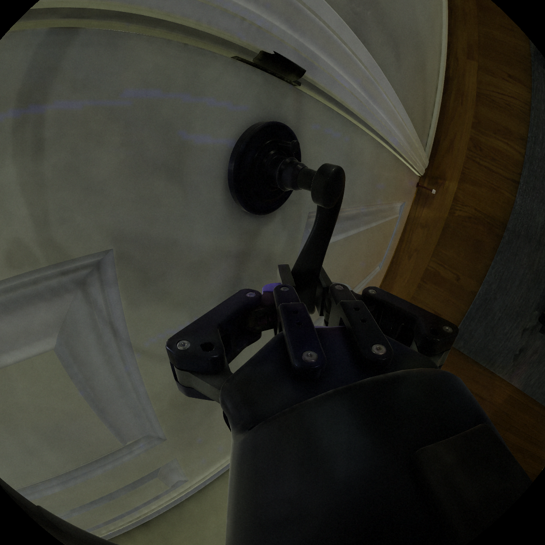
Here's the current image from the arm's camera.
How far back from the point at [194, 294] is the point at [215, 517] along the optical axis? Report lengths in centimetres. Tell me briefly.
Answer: The point at [215, 517] sits 26.3 cm further back.
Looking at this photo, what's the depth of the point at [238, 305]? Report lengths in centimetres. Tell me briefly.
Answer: Estimated at 11.1 cm.
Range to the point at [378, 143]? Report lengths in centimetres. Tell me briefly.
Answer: 28.3 cm or so.
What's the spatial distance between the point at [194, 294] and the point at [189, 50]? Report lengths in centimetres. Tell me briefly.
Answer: About 14.5 cm.
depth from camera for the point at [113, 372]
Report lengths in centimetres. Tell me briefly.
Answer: Roughly 13.7 cm.
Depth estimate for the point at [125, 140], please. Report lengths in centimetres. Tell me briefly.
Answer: I'd say 7.7 cm.
